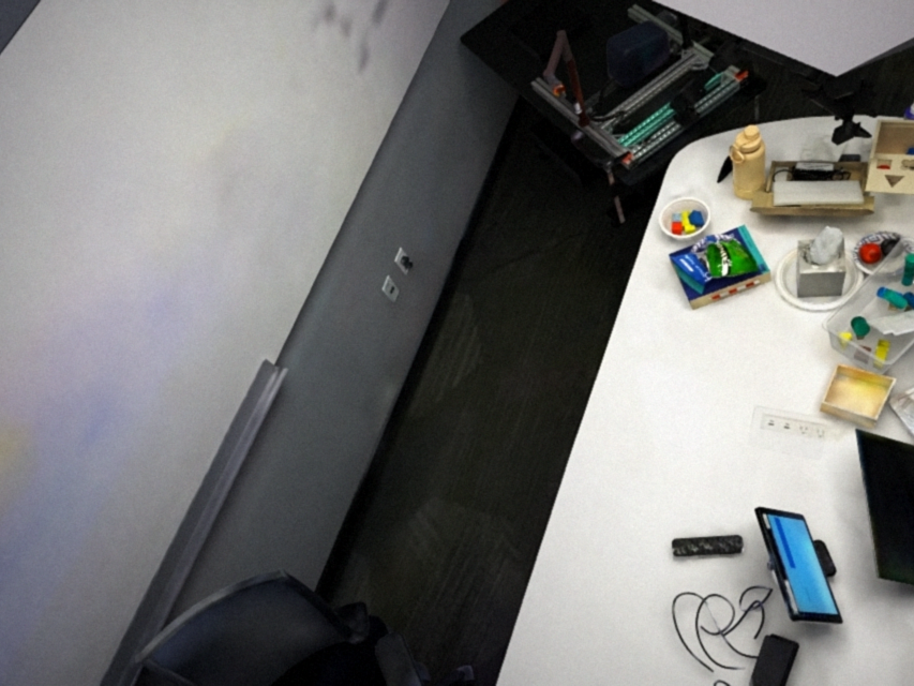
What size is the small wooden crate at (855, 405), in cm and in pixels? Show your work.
Real size: about 13.6 cm
Opposite edges: (848, 421), (865, 370)
Size in pixels = sqrt((865 - 848)^2 + (421 - 370)^2) = 54 px
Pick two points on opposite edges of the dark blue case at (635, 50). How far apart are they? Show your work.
Real size: about 17.8 cm
Opposite edges: (622, 31), (650, 72)
Size in pixels = sqrt((650 - 622)^2 + (72 - 31)^2) = 50 px
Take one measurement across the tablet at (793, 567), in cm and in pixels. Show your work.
Real size: about 14.3 cm
Opposite edges: (772, 577), (829, 552)
Size in pixels = sqrt((829 - 772)^2 + (577 - 552)^2) = 62 px
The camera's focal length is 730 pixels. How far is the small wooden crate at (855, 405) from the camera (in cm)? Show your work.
Distance from the camera = focal length * real size / size in pixels = 730 * 13.6 / 54 = 183.9 cm
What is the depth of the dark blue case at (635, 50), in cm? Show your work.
Distance from the camera = focal length * real size / size in pixels = 730 * 17.8 / 50 = 259.9 cm
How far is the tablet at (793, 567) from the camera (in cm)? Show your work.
Distance from the camera = focal length * real size / size in pixels = 730 * 14.3 / 62 = 168.4 cm
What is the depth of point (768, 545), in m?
1.640
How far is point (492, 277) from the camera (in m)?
3.478
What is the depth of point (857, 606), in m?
1.688
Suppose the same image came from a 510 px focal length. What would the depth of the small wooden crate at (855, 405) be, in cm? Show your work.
Distance from the camera = focal length * real size / size in pixels = 510 * 13.6 / 54 = 128.4 cm
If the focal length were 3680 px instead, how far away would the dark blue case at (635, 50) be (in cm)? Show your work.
Distance from the camera = focal length * real size / size in pixels = 3680 * 17.8 / 50 = 1310.1 cm
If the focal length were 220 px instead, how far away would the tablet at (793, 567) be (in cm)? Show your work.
Distance from the camera = focal length * real size / size in pixels = 220 * 14.3 / 62 = 50.7 cm
